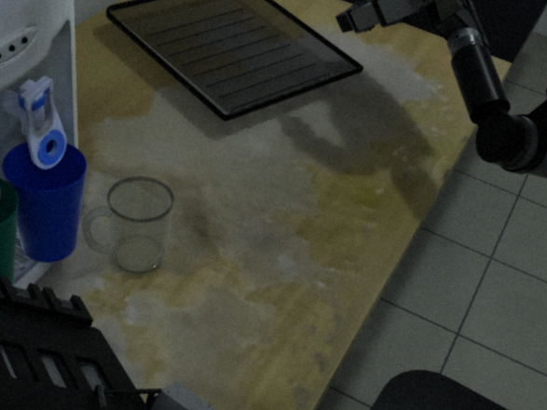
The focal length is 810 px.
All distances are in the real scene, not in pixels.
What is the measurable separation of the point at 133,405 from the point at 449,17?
0.721 m

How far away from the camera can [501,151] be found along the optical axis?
3.107 ft

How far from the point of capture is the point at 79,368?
0.460 meters

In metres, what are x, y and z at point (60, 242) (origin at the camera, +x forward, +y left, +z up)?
(0.833, 0.219, -0.039)

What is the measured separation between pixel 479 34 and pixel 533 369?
3.373 feet

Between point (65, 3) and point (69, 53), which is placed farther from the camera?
point (69, 53)

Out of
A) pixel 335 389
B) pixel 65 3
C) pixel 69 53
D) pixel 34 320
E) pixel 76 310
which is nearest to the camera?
pixel 34 320

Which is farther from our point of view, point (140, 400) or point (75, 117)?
point (75, 117)

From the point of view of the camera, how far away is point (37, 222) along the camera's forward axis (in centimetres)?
80.2

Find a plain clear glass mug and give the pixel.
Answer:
(129, 212)

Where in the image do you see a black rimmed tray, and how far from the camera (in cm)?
(250, 34), 128.4 cm

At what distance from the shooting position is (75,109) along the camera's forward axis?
84.2 centimetres

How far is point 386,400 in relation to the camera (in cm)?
121.9

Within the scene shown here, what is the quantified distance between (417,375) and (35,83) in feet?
2.549

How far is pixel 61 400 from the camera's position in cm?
41.8

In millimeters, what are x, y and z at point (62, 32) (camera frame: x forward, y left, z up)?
(771, 200, 164)

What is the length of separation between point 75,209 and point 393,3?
0.483 m

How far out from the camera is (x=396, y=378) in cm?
125.1

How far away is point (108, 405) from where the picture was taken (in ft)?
1.438
